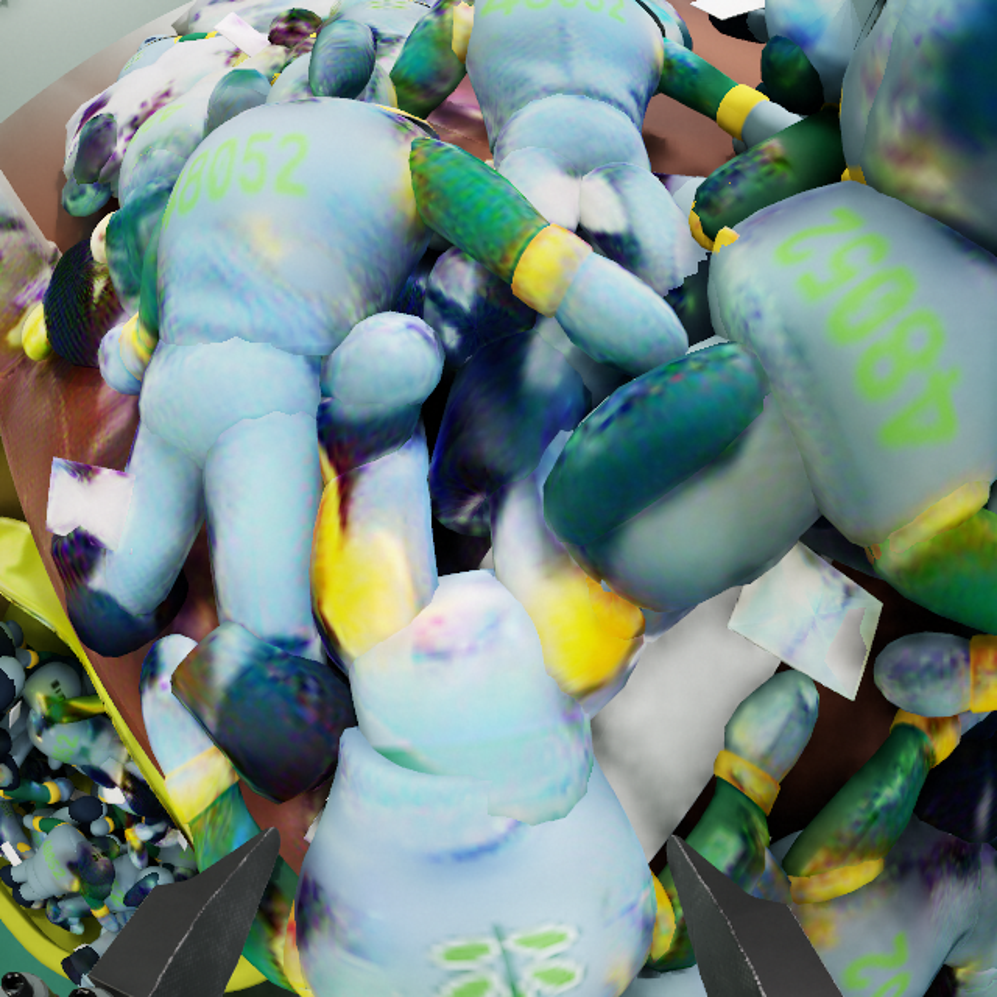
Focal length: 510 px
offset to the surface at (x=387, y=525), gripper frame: 2.2 cm left, 6.9 cm up, 3.2 cm forward
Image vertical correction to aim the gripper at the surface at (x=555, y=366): Up
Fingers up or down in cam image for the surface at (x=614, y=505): Up
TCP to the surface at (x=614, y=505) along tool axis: 1.5 cm
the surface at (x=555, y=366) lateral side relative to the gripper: Right
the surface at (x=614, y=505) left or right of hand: Right
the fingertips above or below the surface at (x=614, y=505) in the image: Below
